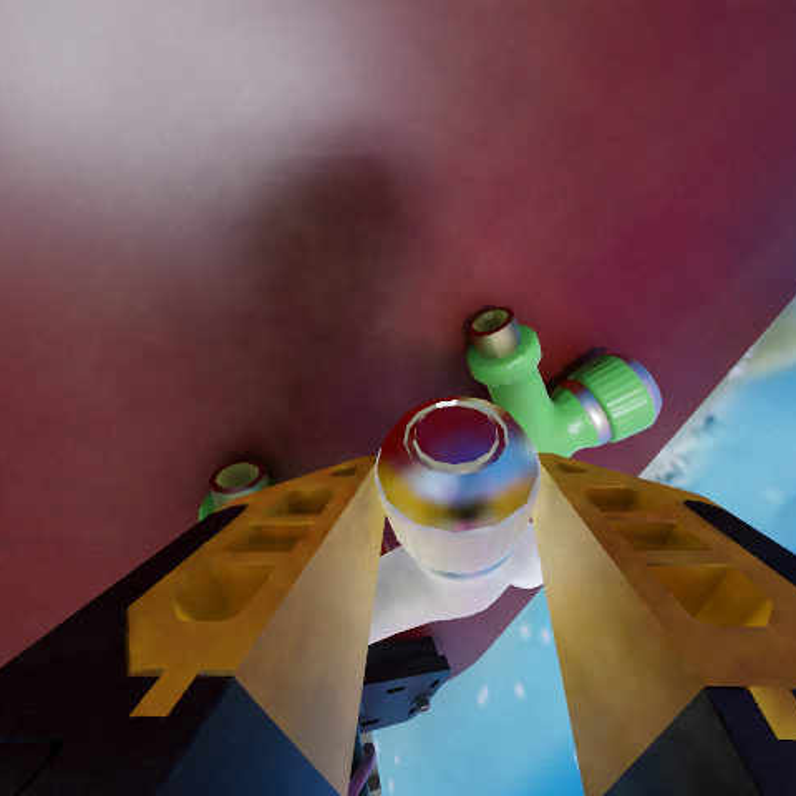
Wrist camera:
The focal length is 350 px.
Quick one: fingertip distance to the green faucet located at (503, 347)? 5.4 centimeters
